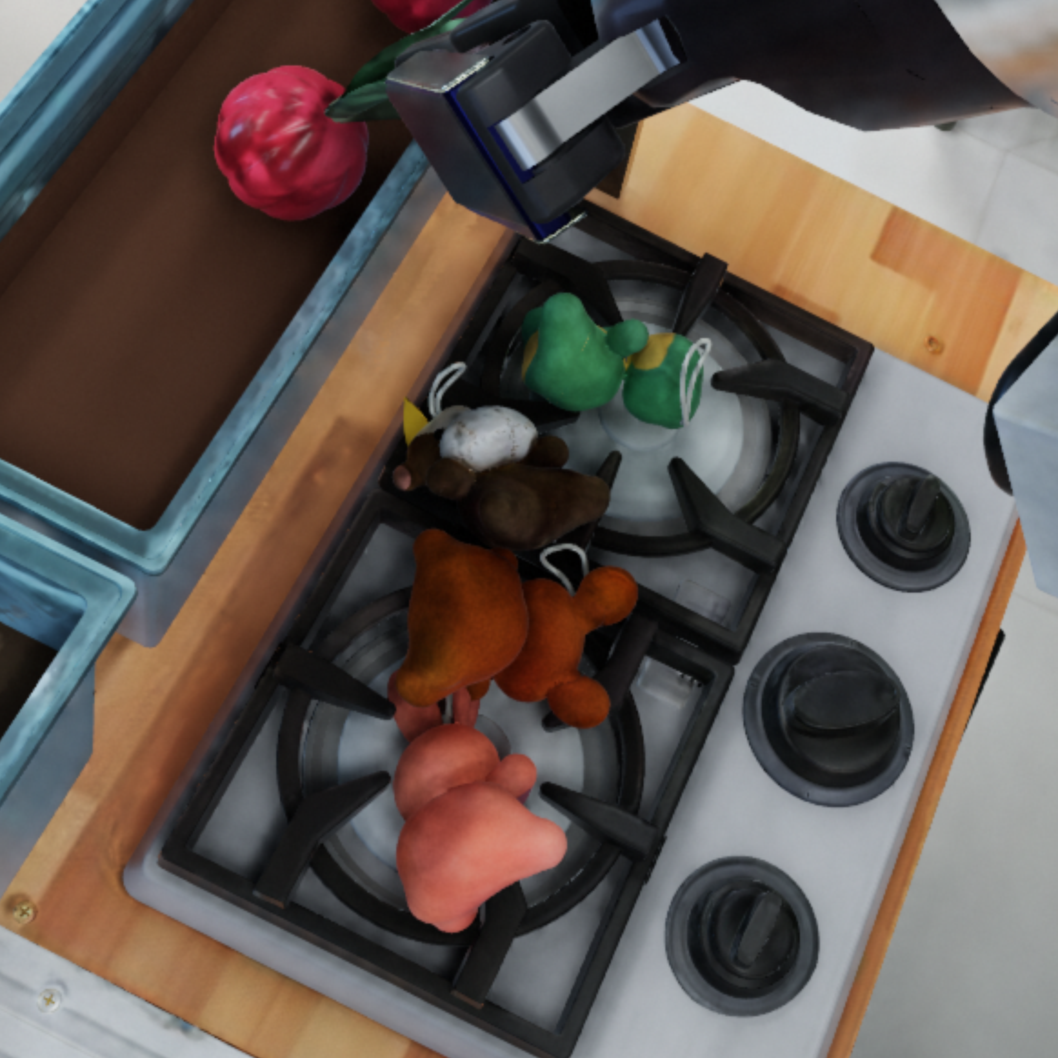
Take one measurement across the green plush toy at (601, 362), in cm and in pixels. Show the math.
Actual size: about 6.8 cm
Edges: (522, 336), (701, 395)
Size in pixels = sqrt((701 - 522)^2 + (395 - 336)^2) = 188 px
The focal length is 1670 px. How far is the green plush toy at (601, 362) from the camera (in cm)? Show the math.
Distance = focal length * actual size / size in pixels = 1670 * 6.8 / 188 = 60.4 cm
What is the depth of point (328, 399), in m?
0.60
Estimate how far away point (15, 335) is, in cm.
43.9
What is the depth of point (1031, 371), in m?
0.24
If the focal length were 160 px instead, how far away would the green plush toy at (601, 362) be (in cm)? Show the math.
Distance = focal length * actual size / size in pixels = 160 * 6.8 / 188 = 5.8 cm
